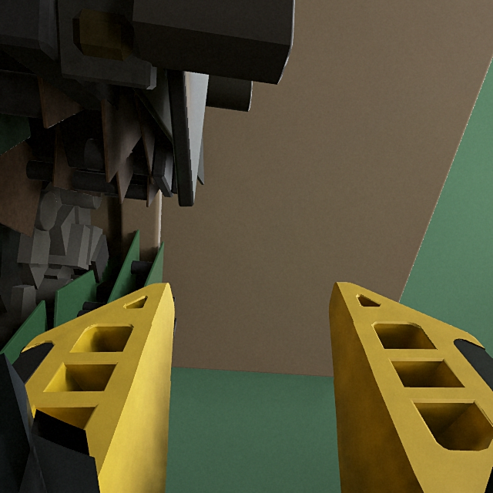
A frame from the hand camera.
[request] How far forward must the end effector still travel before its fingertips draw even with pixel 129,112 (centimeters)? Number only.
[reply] 9.5
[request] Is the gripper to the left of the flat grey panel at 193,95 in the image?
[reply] No.
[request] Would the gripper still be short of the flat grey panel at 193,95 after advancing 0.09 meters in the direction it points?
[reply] No.
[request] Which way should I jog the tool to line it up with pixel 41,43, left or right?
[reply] left
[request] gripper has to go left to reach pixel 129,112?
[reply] Yes.
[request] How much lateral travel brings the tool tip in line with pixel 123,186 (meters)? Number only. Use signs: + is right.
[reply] -0.074
